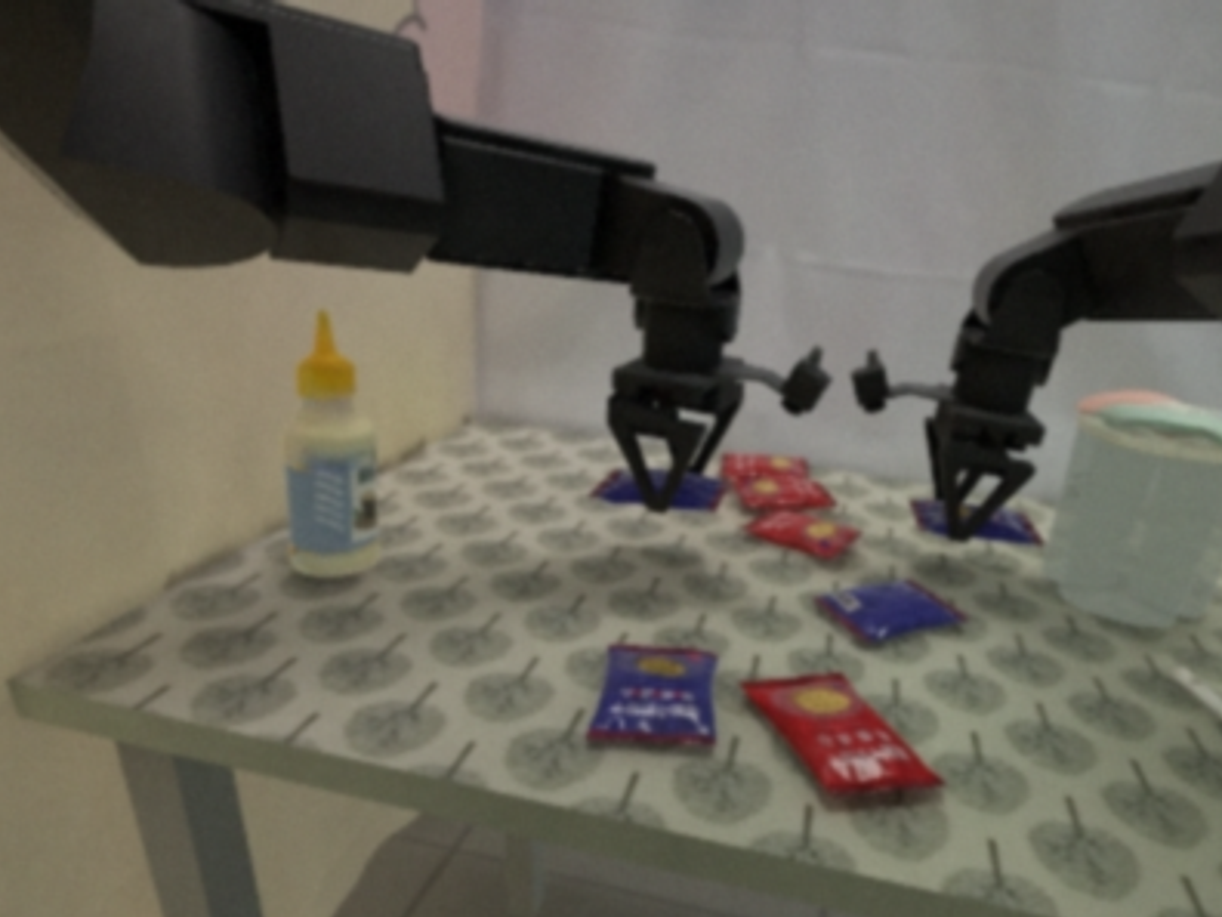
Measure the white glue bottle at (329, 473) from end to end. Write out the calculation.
Physical span ≈ 12.3 cm
Endpoints: (327, 402), (333, 577)
Span in the image = √((333 − 327)² + (577 − 402)²) = 175 px
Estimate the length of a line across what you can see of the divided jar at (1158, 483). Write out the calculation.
Physical span ≈ 16.6 cm
Endpoints: (1120, 623), (1181, 404)
Span in the image = √((1181 − 1120)² + (623 − 404)²) = 227 px
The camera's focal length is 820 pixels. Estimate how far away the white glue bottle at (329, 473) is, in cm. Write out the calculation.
Distance = focal length × physical span / span in the image = 820 × 12.3 / 175 = 57.6 cm
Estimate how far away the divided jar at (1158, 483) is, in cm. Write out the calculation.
Distance = focal length × physical span / span in the image = 820 × 16.6 / 227 = 60.0 cm
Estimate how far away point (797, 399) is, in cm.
54.9
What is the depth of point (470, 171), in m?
0.459
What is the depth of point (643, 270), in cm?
52.2
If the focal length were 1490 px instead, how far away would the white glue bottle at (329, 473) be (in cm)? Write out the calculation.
Distance = focal length × physical span / span in the image = 1490 × 12.3 / 175 = 104.7 cm
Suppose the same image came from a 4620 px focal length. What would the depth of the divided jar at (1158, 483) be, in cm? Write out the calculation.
Distance = focal length × physical span / span in the image = 4620 × 16.6 / 227 = 337.9 cm
